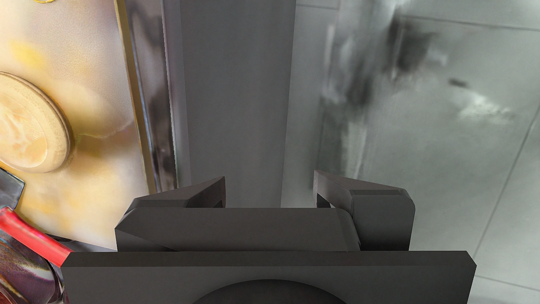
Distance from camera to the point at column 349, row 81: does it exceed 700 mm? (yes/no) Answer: yes
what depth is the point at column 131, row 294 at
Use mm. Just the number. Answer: 103
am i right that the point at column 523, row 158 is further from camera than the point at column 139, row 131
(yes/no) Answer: yes
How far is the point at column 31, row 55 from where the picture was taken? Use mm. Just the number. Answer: 396
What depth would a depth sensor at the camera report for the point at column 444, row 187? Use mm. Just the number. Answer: 1226
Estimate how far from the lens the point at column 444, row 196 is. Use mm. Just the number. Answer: 1242
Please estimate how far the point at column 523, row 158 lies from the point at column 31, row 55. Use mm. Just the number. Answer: 1184
